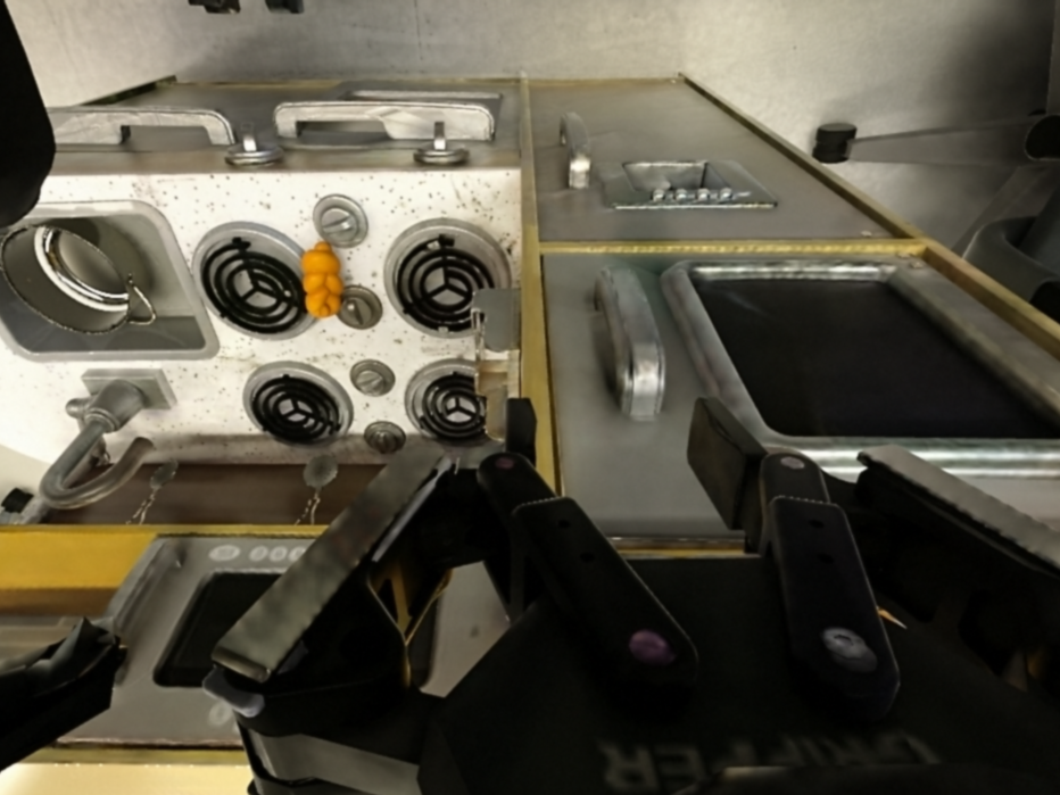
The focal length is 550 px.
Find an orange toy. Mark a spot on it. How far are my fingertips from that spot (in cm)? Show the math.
Where the fingertips would meet: at (610, 420), depth ≈ 17.0 cm
Orange toy: at (319, 304), depth ≈ 57.0 cm
Forward = object depth - fingertip depth = 57.0 - 17.0 = 40.0 cm
Right of the fingertips ≈ -22.4 cm
Down from the fingertips ≈ -11.2 cm
Total distance = sqrt(forward^2 + right^2 + down^2) = sqrt(40.0^2 + (-22.4)^2 + (-11.2)^2) = 47.2 cm
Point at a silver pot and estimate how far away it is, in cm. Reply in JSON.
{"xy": [63, 263], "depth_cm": 65.7}
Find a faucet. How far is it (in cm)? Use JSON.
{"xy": [133, 455], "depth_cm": 56.0}
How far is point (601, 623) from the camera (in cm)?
7.5
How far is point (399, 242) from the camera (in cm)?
55.3
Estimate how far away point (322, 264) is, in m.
0.553
